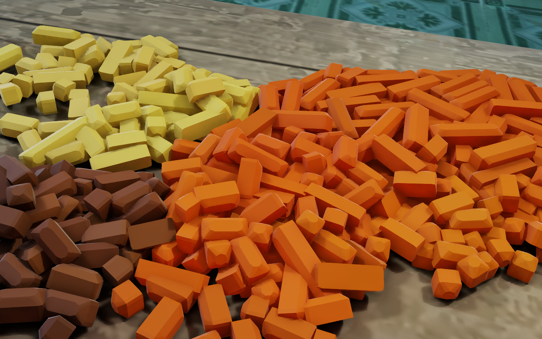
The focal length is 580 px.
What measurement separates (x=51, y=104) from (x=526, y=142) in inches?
7.55

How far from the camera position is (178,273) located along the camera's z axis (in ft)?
0.560

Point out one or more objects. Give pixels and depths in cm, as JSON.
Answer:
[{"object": "yellow block", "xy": [42, 99], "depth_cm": 23.9}, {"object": "orange brick", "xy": [160, 322], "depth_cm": 15.9}]

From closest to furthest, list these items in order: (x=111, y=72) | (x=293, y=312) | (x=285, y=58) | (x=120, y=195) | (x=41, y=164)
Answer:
(x=293, y=312) → (x=120, y=195) → (x=41, y=164) → (x=111, y=72) → (x=285, y=58)

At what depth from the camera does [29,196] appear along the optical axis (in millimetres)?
176

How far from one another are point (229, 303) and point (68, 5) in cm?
22.8

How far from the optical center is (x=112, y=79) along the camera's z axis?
0.262 meters

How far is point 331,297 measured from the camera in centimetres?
16.7

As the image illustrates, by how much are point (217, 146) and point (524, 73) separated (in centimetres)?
18.5

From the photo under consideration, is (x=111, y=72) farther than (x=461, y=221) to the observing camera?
Yes

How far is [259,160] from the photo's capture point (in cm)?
20.3

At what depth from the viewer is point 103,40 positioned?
27.8cm

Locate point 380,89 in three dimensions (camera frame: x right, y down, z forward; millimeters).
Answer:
(49, -36, 258)

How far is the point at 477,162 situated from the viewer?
0.213 metres

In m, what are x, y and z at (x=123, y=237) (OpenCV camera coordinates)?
(-0.045, 0.021, 0.176)

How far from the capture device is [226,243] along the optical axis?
17.5cm

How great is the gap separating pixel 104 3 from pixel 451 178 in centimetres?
22.7

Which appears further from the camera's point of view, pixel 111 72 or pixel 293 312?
pixel 111 72
